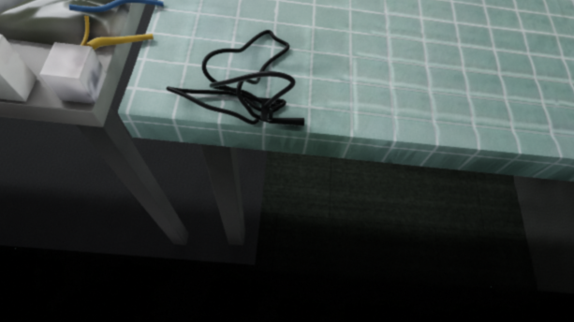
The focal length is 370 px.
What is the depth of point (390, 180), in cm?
122.7
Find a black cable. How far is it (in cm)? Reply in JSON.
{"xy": [247, 95], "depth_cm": 39.9}
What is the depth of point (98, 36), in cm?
40.6
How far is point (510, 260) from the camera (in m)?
1.15
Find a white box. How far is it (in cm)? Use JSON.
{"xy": [14, 83], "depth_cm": 35.8}
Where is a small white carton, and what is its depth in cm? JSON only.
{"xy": [77, 67], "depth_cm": 35.3}
